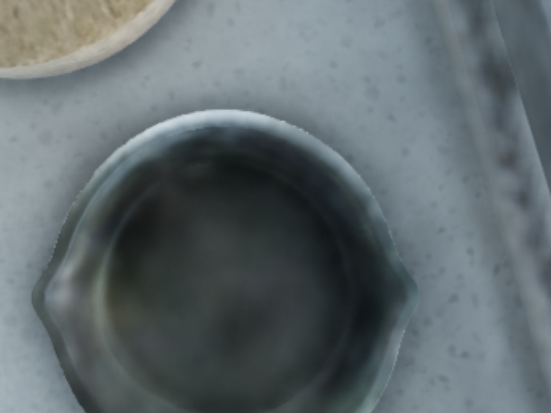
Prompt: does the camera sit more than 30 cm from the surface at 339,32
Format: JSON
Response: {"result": false}

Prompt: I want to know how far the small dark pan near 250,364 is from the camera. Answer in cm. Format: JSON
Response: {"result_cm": 22.8}

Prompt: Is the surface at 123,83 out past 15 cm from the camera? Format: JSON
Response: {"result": true}

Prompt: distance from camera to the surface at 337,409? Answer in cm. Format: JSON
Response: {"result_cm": 21.4}

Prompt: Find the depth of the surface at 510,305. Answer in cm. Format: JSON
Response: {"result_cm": 24.0}

